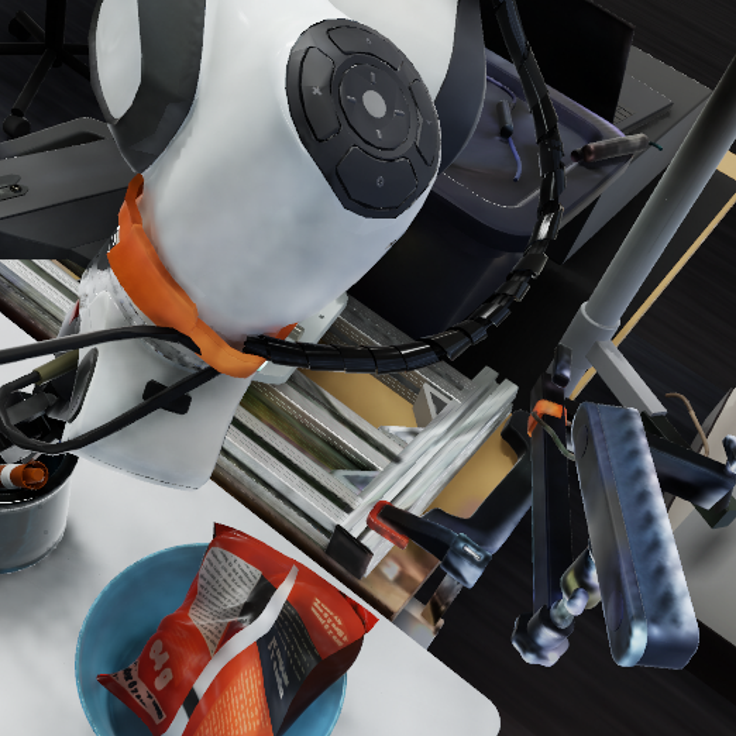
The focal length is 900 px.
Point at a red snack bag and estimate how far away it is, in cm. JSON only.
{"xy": [270, 667], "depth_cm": 58.0}
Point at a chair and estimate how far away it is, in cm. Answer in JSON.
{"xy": [14, 120], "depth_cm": 223.7}
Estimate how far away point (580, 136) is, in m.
0.974
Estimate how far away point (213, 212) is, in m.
0.326
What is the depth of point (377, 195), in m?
0.313
